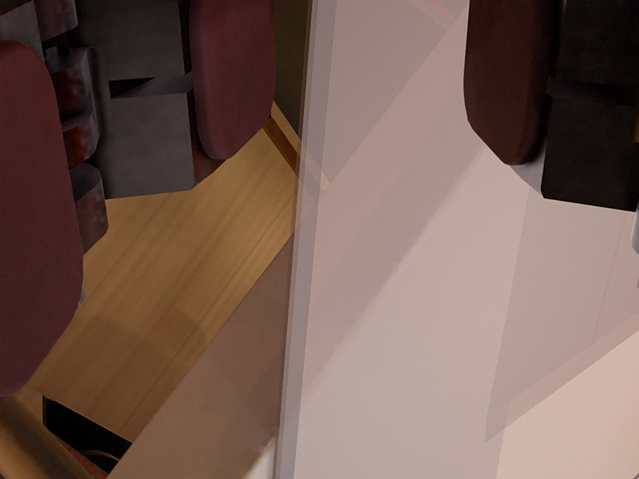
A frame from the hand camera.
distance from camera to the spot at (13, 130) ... 6.6 centimetres
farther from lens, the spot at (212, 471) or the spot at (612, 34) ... the spot at (212, 471)
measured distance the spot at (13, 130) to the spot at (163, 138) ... 4.5 centimetres
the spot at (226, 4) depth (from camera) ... 11.2 centimetres
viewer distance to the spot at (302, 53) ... 89.5 centimetres
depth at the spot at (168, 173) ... 11.2 centimetres
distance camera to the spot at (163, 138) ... 11.0 centimetres
